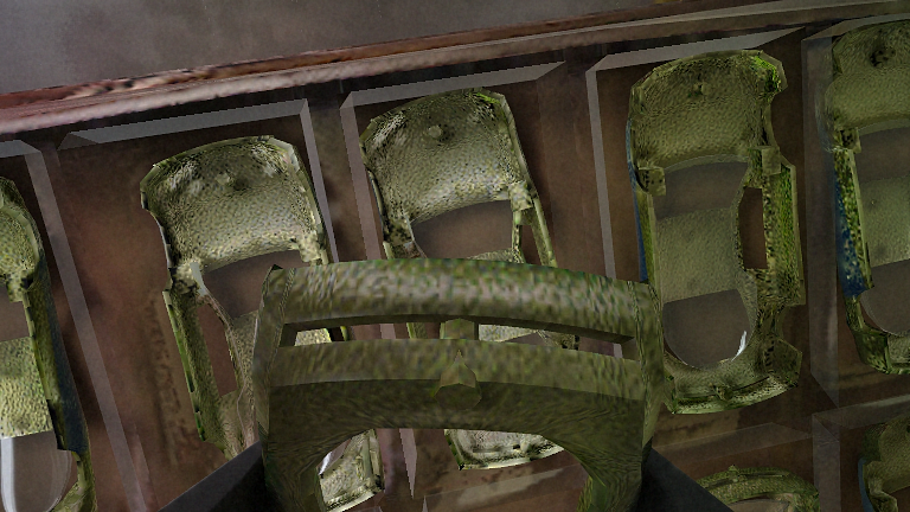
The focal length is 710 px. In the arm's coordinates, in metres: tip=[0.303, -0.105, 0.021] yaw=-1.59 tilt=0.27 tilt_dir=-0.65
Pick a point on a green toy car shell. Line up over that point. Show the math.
Green toy car shell: pixel (729, 339)
Where the gripper would land: (401, 285)
Gap right in the picture ≈ 0.124 m
Gap up in the picture ≈ -0.030 m
Picture right, in the arm's axes = (cos(yaw), sin(yaw)) = (cos(-1.59), sin(-1.59)) = (-0.019, -1.000)
Picture up, in the arm's axes = (-sin(yaw), cos(yaw)) = (1.000, -0.019)
Move = gap right × picture right + gap up × picture up = 0.124 × (-0.019, -1.000) + (-0.030) × (1.000, -0.019) = (-0.032, -0.123) m
New position = tip + move = (0.303, -0.105) + (-0.032, -0.123) = (0.271, -0.228) m
Length of the move = √((-0.032)² + (-0.123)²) = 0.127 m
Lined up before the move (within 0.02 m)? 0.127 ≥ 0.02, so no
